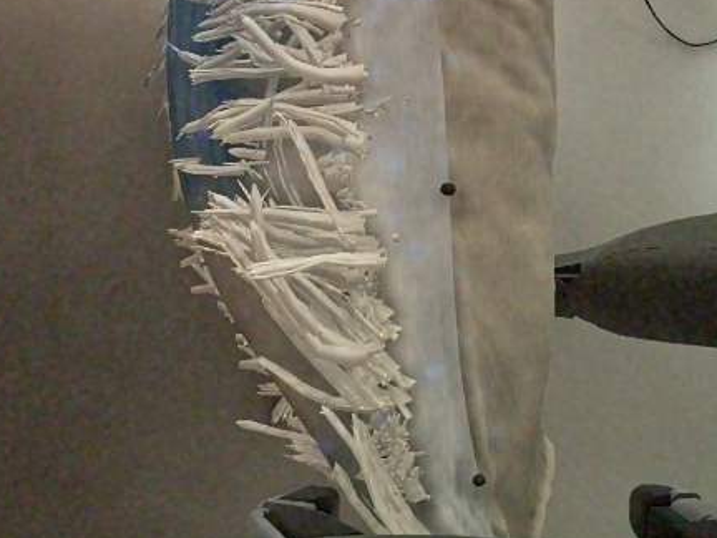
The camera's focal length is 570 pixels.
The front-to-back separation from the fringed pillow at column 369, row 102 back to the surface at column 643, row 442 is 0.509 m.
The distance between the lens and the surface at column 420, row 313 is 0.151 m.
The distance from the camera to the surface at column 694, row 321 comes out to 0.314 m.
Between the surface at column 478, row 314 and the surface at column 626, row 198, the lens is nearest to the surface at column 478, row 314.
The distance from the camera to the surface at column 447, row 67 is 0.159 m.
